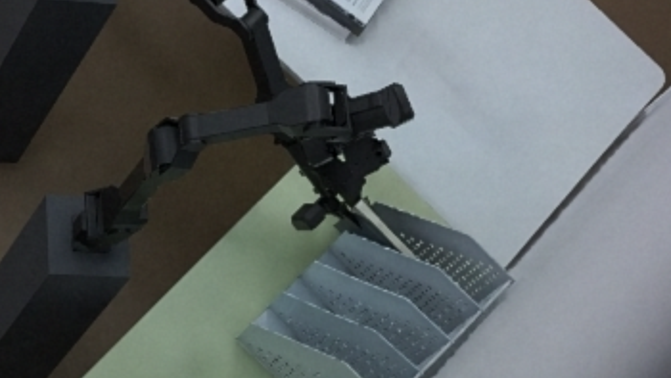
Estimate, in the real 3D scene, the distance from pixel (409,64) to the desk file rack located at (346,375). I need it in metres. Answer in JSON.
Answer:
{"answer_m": 0.75}
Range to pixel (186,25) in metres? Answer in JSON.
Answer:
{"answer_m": 5.23}
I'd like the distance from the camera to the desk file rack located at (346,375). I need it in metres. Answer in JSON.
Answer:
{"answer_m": 4.03}
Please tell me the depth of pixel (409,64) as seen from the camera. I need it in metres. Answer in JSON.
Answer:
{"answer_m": 4.54}
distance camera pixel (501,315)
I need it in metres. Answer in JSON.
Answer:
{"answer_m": 3.93}
